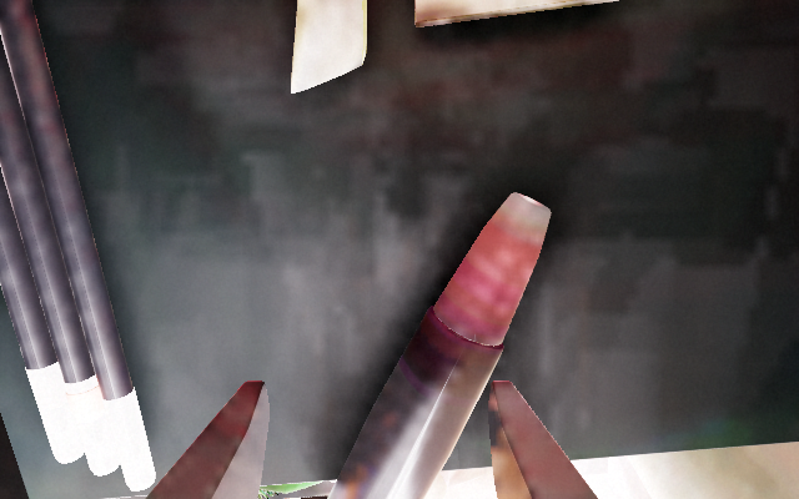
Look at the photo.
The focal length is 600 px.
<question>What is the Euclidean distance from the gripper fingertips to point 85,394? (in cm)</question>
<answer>Approx. 9cm</answer>
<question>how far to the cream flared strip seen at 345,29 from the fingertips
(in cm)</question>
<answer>Approx. 8cm</answer>
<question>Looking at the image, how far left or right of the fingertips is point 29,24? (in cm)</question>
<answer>8cm left</answer>
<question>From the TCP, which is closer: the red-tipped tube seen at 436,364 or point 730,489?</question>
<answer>The red-tipped tube seen at 436,364</answer>
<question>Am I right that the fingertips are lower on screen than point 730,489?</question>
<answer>No</answer>
